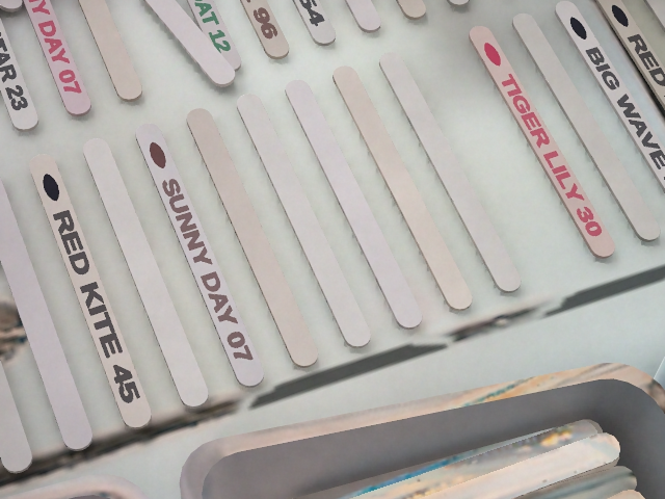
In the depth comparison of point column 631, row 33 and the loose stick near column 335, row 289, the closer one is the loose stick near column 335, row 289.
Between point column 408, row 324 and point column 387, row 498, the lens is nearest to point column 387, row 498.
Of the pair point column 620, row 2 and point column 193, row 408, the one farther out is point column 620, row 2.
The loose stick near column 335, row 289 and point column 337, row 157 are 5.6 centimetres apart.
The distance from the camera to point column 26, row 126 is 45.1 centimetres.
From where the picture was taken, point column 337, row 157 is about 46.1 centimetres away.
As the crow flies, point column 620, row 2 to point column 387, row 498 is 25.1 centimetres.
